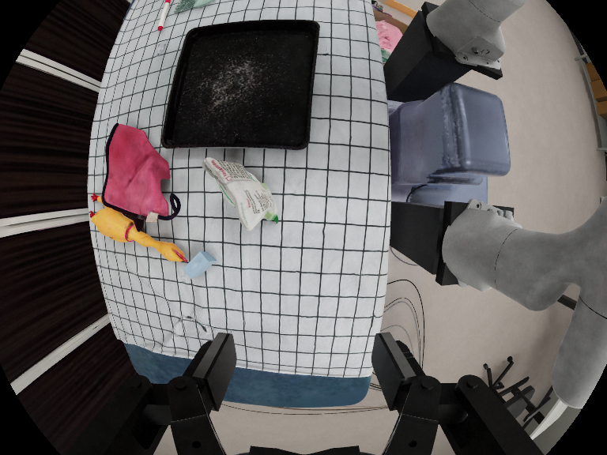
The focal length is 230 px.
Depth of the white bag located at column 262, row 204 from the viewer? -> 30.1 centimeters
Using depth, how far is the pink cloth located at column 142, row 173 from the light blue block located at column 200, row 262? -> 20.8 centimeters
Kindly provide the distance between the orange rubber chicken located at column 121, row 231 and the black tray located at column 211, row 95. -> 33.6 centimeters
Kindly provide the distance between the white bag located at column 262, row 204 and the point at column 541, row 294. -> 39.1 centimeters
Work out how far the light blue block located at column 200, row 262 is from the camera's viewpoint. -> 36.7 centimeters
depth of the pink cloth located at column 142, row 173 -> 35.4 centimeters
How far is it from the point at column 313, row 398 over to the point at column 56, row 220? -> 91.7 centimeters
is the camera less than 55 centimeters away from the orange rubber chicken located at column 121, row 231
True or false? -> true
